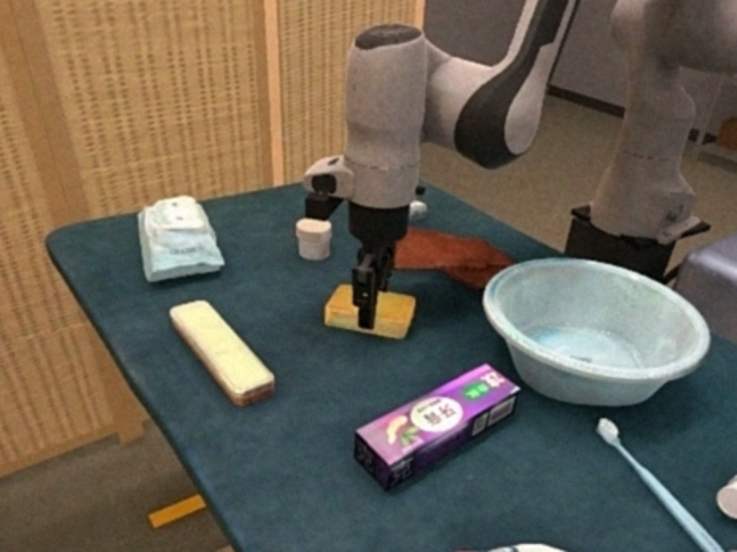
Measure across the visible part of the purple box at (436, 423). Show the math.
Real span ≈ 6.4 cm
Edge pixels: (421, 397), (453, 450)
Span in pixels = √((453 − 421)² + (450 − 397)²) = 62 px
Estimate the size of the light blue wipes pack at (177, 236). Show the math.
Real span ≈ 10.2 cm
Edge pixels: (140, 243), (213, 231)
Span in pixels = √((213 − 140)² + (243 − 231)²) = 74 px
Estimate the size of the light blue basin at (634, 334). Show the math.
Real span ≈ 24.4 cm
Edge pixels: (487, 316), (708, 353)
Span in pixels = √((708 − 487)² + (353 − 316)²) = 224 px
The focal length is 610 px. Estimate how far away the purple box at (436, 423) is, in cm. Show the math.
Depth = focal length × real span ÷ span in pixels = 610 × 6.4 ÷ 62 = 63.0 cm
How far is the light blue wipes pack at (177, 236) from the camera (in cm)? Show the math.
Depth = focal length × real span ÷ span in pixels = 610 × 10.2 ÷ 74 = 84.1 cm
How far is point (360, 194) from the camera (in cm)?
69.4
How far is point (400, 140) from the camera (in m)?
0.66
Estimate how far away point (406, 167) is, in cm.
68.2
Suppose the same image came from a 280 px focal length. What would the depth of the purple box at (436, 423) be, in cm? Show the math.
Depth = focal length × real span ÷ span in pixels = 280 × 6.4 ÷ 62 = 28.9 cm
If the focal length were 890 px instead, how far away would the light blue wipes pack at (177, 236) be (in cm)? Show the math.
Depth = focal length × real span ÷ span in pixels = 890 × 10.2 ÷ 74 = 122.7 cm
